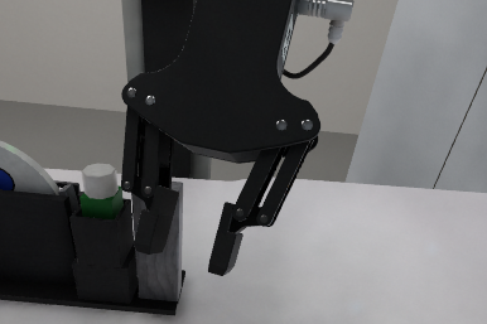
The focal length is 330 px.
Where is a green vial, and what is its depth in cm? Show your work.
Pixel: (95, 188)
Edge pixels: (101, 164), (101, 217)
Apparent span = 217 − 164 = 53 px
Physical span ≈ 3.4 cm
Distance = focal length × physical span / apparent span = 330 × 3.4 / 53 = 21.2 cm
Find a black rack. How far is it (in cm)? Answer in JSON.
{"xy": [81, 272], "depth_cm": 23.1}
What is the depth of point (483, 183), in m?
0.565
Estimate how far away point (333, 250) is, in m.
0.337
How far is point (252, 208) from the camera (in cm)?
14.1
